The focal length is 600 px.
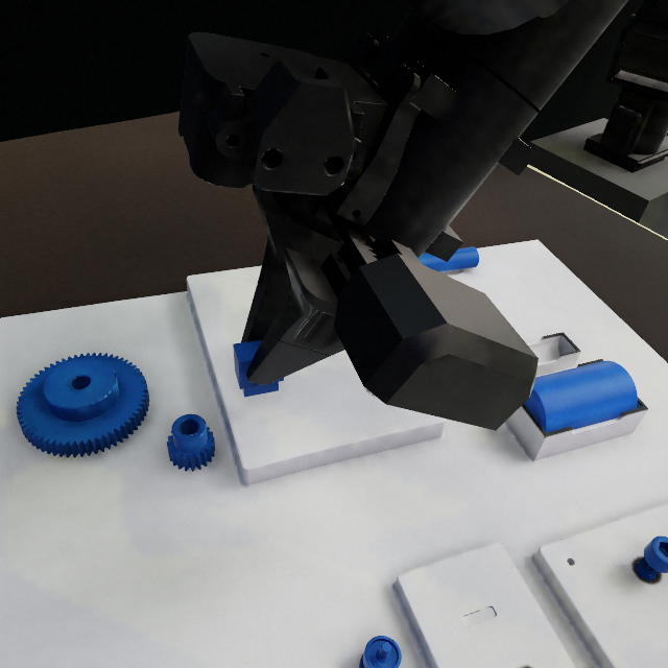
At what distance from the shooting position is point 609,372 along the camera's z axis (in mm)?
311

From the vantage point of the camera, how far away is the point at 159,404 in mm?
312

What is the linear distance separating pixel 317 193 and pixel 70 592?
0.612 ft

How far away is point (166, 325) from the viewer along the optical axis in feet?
1.171

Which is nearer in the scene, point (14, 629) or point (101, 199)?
point (14, 629)

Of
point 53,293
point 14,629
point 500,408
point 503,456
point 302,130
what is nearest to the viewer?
point 302,130

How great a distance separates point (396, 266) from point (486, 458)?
0.534ft

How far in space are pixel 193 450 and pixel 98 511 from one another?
0.157 feet

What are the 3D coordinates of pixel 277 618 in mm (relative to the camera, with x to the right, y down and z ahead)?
(-23, 113, 236)

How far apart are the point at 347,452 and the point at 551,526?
0.101 m

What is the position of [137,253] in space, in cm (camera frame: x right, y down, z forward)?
(-13.9, -5.7, 41.9)

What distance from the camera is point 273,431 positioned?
28.8 centimetres

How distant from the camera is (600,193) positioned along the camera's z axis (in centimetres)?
58.6

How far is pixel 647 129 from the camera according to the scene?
0.578 m

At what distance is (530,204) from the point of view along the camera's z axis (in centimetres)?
52.2

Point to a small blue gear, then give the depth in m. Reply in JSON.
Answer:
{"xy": [192, 440], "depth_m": 0.273}

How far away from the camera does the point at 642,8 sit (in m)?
0.510

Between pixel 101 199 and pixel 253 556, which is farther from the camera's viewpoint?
pixel 101 199

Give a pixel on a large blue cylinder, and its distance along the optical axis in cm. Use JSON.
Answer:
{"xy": [563, 406], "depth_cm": 29.5}
